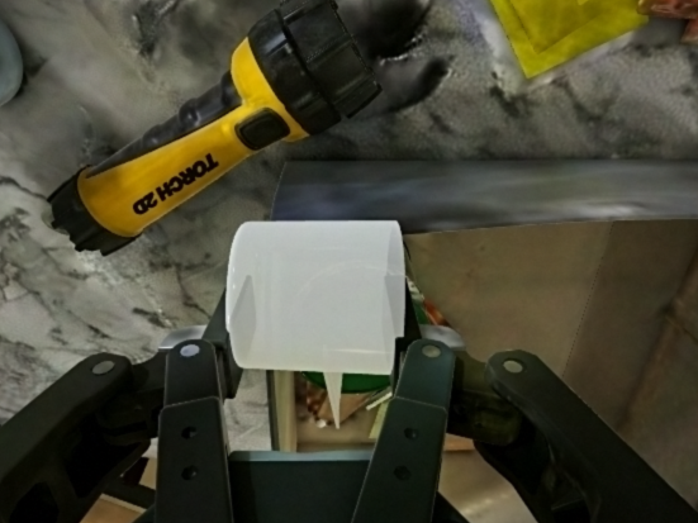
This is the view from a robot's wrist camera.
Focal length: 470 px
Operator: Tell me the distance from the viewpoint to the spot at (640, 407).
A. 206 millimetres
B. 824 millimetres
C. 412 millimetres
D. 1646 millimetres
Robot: C
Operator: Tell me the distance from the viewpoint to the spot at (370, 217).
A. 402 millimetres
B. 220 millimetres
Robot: B
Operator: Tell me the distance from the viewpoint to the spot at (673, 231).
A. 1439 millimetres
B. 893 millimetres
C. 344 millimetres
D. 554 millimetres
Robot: C
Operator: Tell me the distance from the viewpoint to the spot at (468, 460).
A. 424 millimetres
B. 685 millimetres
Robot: A
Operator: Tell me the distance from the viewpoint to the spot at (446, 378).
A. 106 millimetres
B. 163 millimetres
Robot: A
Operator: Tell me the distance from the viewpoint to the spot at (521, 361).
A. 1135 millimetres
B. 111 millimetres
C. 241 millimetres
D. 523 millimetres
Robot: B
